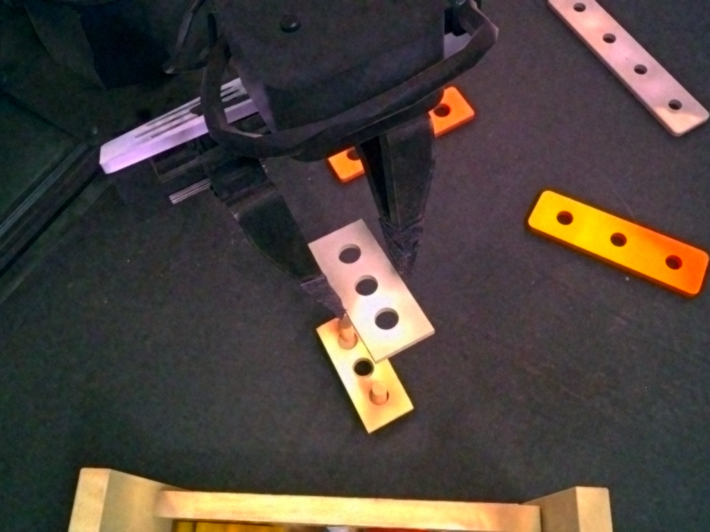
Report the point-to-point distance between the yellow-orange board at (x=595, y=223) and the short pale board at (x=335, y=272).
Roughly 202 millimeters in a straight line.

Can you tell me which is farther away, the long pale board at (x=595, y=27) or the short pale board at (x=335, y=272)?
That would be the long pale board.

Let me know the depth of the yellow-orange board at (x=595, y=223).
About 418 millimeters from the camera.

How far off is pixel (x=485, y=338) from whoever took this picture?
It's about 397 millimeters away.

